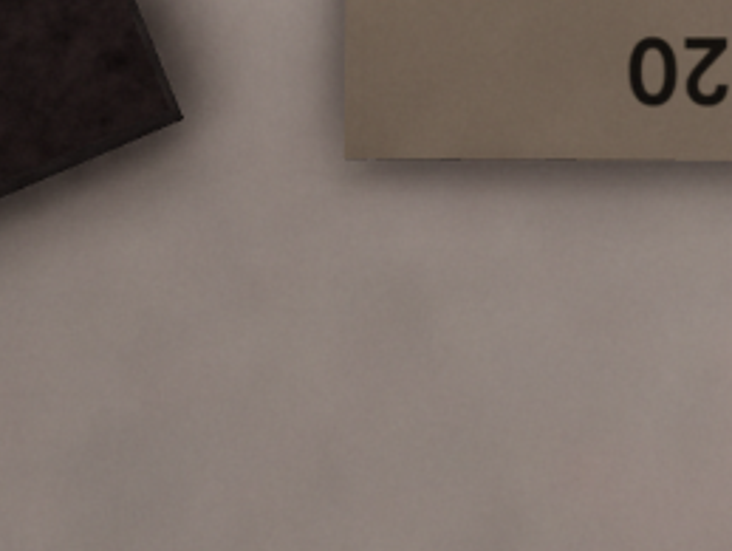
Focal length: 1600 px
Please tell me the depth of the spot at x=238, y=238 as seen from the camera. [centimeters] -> 18.3 cm, roughly.
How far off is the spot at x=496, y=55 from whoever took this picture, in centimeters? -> It's roughly 17.9 cm from the lens.
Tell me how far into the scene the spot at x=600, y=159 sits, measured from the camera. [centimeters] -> Somewhere near 17.7 cm.
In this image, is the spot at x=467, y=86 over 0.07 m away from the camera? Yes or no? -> yes
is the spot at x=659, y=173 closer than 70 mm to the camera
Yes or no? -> no
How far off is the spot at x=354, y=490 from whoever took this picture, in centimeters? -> 18.1 cm from the camera.
